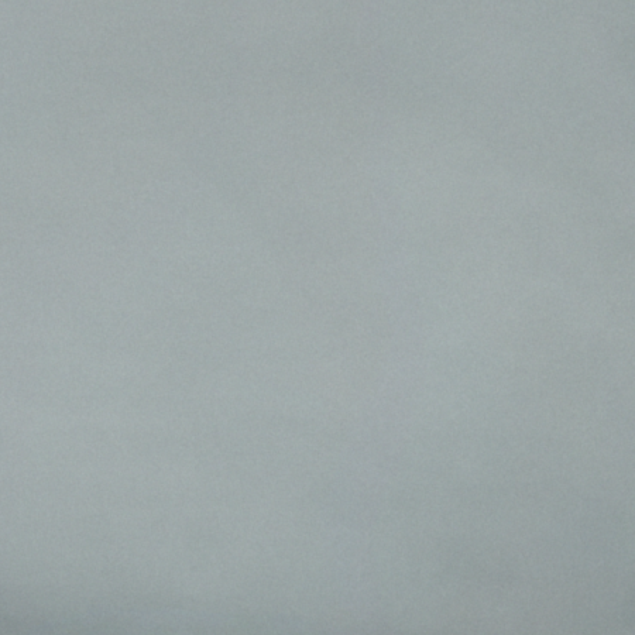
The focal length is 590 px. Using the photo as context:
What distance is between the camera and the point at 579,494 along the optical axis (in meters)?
0.051

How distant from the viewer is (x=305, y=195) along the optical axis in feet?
0.118

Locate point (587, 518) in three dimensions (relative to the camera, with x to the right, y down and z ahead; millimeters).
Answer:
(28, 19, 53)

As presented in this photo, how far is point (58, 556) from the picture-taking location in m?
0.051

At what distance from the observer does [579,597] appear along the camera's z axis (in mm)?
61

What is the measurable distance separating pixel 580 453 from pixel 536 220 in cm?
2.3

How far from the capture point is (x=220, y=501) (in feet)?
0.158

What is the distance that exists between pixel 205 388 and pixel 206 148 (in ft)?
0.058

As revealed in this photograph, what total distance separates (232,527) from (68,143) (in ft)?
0.116

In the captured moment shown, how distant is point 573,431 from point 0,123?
49 mm

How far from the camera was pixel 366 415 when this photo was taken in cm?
4.5

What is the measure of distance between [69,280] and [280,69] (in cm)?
1.9

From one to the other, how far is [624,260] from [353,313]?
0.068ft

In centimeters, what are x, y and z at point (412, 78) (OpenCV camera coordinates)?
(0.6, -1.4, 3.3)

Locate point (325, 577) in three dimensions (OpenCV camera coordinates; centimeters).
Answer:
(0.1, 2.6, 5.5)

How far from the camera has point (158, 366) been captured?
0.041 metres

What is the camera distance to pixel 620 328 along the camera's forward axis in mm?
42

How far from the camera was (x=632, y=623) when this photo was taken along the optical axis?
66 millimetres
